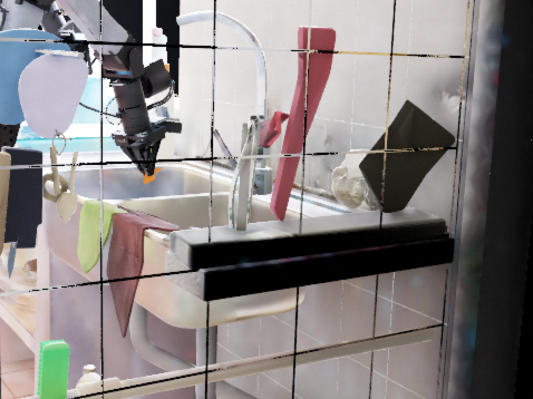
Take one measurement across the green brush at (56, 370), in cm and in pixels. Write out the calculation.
True size ≈ 3.5 cm
Edge pixels: (39, 369), (67, 371)
Size in the image = √((67 - 39)² + (371 - 369)²) = 28 px
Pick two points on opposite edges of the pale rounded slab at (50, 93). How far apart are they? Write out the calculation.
True size ≈ 8.0 cm
Edge pixels: (19, 83), (79, 103)
Size in the image = √((79 - 19)² + (103 - 83)²) = 63 px
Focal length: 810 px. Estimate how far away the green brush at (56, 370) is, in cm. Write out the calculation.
Depth = focal length × true size / size in the image = 810 × 3.5 / 28 = 101.2 cm
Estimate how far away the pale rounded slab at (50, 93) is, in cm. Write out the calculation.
Depth = focal length × true size / size in the image = 810 × 8.0 / 63 = 102.9 cm
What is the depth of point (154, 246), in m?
1.292
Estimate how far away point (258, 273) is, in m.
1.120
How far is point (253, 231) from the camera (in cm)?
115.8
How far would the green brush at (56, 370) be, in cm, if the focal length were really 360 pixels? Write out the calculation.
Depth = focal length × true size / size in the image = 360 × 3.5 / 28 = 45.0 cm
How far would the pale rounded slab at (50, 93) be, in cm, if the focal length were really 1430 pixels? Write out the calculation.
Depth = focal length × true size / size in the image = 1430 × 8.0 / 63 = 181.6 cm
